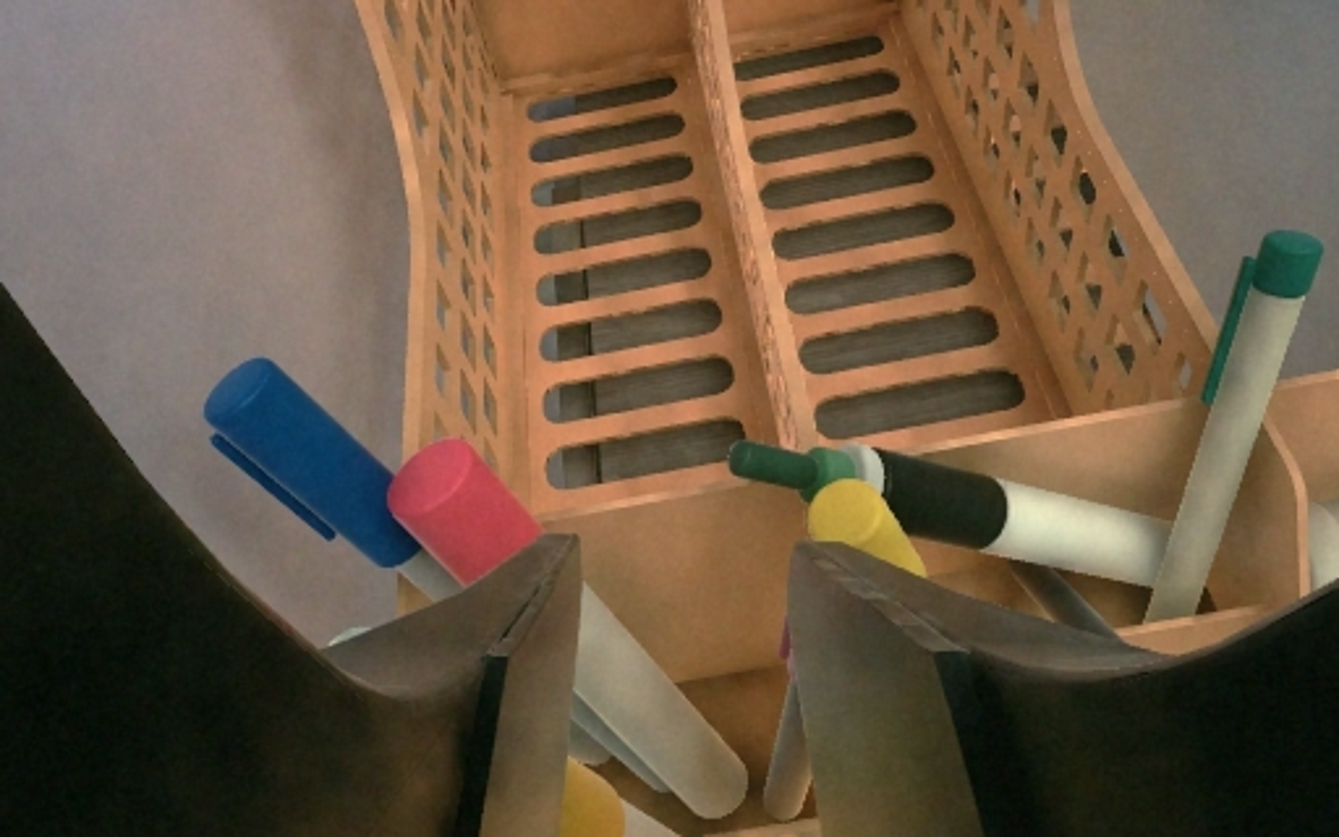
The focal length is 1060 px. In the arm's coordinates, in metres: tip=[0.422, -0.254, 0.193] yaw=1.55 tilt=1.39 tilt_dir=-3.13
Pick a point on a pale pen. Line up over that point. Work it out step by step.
Pale pen: pixel (1238, 377)
Spot straight below the gripper: below the picture
Gap right in the picture ≈ 0.088 m
Gap up in the picture ≈ 0.049 m
Picture right, in the arm's axes = (cos(yaw), sin(yaw)) = (cos(1.55), sin(1.55)) = (0.021, 1.000)
Picture up, in the arm's axes = (-sin(yaw), cos(yaw)) = (-1.000, 0.021)
Move = gap right × picture right + gap up × picture up = 0.088 × (0.021, 1.000) + 0.049 × (-1.000, 0.021) = (-0.047, 0.089) m
Target = tip + move = (0.422, -0.254) + (-0.047, 0.089) = (0.375, -0.165) m
Length of the move = √((-0.047)² + 0.089²) = 0.101 m
Lined up to begin with (within 0.02 m)? 0.101 ≥ 0.02, so no
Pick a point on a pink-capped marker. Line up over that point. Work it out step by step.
Pink-capped marker: pixel (605, 670)
Spot straight below the gripper: below the picture
Gap right in the picture ≈ -0.029 m
Gap up in the picture ≈ 0.016 m
Picture right, in the arm's axes = (cos(yaw), sin(yaw)) = (cos(1.55), sin(1.55)) = (0.021, 1.000)
Picture up, in the arm's axes = (-sin(yaw), cos(yaw)) = (-1.000, 0.021)
Move = gap right × picture right + gap up × picture up = -0.029 × (0.021, 1.000) + 0.016 × (-1.000, 0.021) = (-0.017, -0.029) m
Target = tip + move = (0.422, -0.254) + (-0.017, -0.029) = (0.405, -0.283) m
Length of the move = √((-0.017)² + (-0.029)²) = 0.034 m
Lined up to begin with (within 0.02 m)? 0.034 ≥ 0.02, so no
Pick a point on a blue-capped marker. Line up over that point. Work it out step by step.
Blue-capped marker: pixel (249, 404)
Spot straight below the gripper: below the picture
Gap right in the picture ≈ -0.071 m
Gap up in the picture ≈ 0.033 m
Picture right, in the arm's axes = (cos(yaw), sin(yaw)) = (cos(1.55), sin(1.55)) = (0.021, 1.000)
Picture up, in the arm's axes = (-sin(yaw), cos(yaw)) = (-1.000, 0.021)
Move = gap right × picture right + gap up × picture up = -0.071 × (0.021, 1.000) + 0.033 × (-1.000, 0.021) = (-0.034, -0.070) m
Target = tip + move = (0.422, -0.254) + (-0.034, -0.070) = (0.388, -0.324) m
Length of the move = √((-0.034)² + (-0.070)²) = 0.078 m
Lined up to begin with (within 0.02 m)? 0.078 ≥ 0.02, so no
